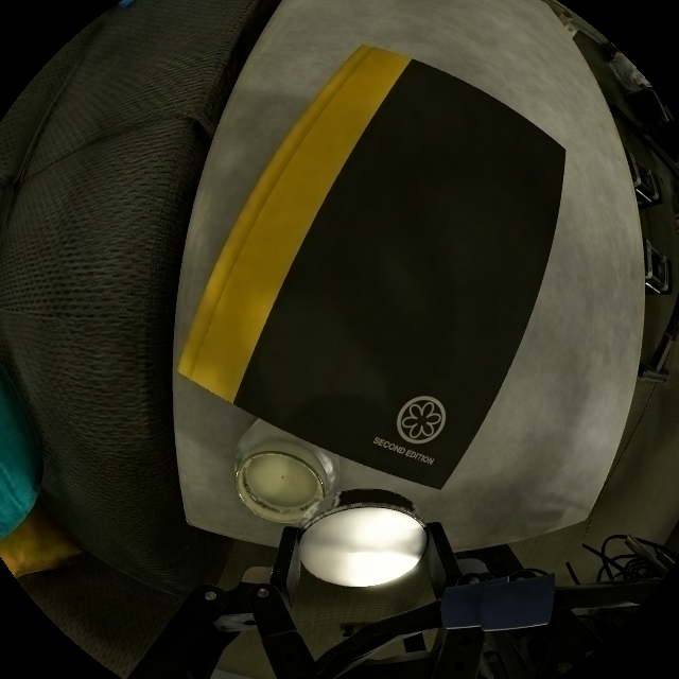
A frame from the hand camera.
how far up or down should you move the gripper, in its own frame, to line up on the black book?
[a] down: 14.3 cm
[b] up: 14.3 cm
Answer:
b
what sideways move puts the gripper in line with the black book?
Answer:
Right: 1.8 cm
How much farther forward along the gripper's axis is the black book than the fingertips?
Answer:
1.6 cm
